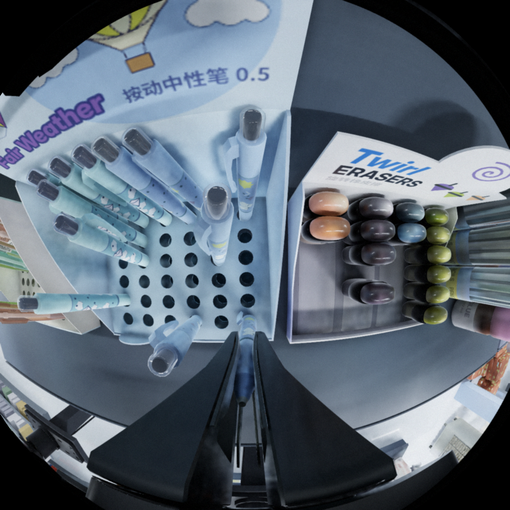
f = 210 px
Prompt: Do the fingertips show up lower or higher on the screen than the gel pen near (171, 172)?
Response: lower

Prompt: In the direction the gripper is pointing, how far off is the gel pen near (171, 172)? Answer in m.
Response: 0.017

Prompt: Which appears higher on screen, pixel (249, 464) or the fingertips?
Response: the fingertips

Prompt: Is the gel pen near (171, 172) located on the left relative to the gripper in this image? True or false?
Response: true

